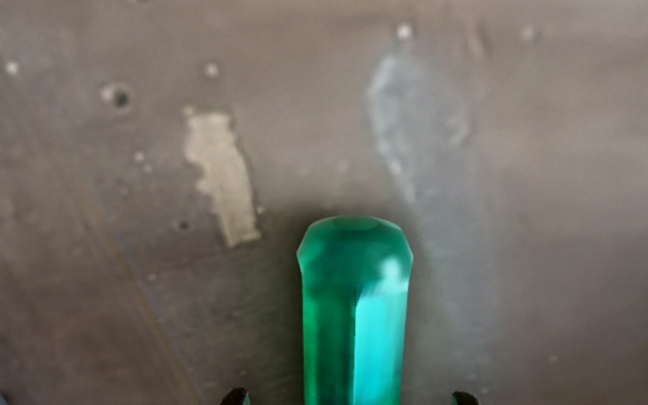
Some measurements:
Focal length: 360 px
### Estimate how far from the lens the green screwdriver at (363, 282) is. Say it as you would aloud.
Sixty-nine millimetres.

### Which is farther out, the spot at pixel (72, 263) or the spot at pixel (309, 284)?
The spot at pixel (72, 263).

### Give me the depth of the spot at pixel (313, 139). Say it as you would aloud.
Ninety-one millimetres.

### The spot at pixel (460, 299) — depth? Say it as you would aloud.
Ninety-nine millimetres.

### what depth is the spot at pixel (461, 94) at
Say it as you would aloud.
Eighty-seven millimetres.

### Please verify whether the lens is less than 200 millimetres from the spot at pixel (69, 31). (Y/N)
Y.

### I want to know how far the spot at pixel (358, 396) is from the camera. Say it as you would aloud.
Seventy-eight millimetres.

